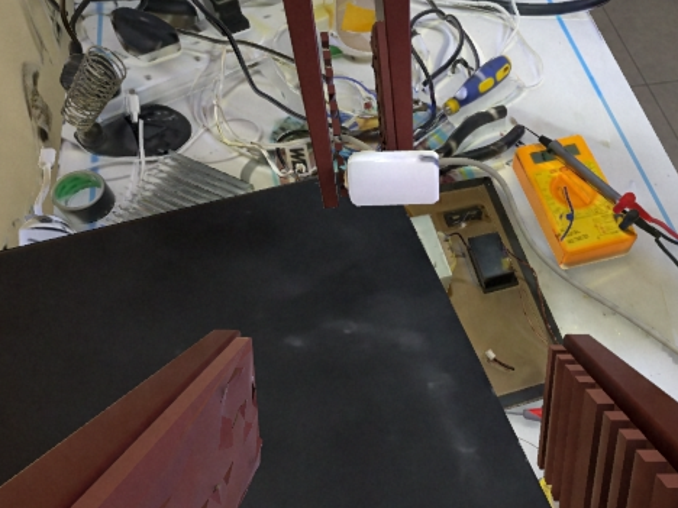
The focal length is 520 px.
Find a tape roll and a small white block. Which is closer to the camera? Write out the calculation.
Tape roll: pixel (63, 191), depth ≈ 47.5 cm
Small white block: pixel (407, 181), depth ≈ 11.7 cm
Depths: 11.7 < 47.5
Answer: small white block
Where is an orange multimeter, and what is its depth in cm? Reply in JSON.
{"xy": [538, 174], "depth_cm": 49.0}
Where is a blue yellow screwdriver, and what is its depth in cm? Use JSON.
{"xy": [499, 70], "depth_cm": 55.3}
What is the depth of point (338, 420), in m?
0.16
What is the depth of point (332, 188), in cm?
14.0
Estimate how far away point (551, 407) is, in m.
0.07
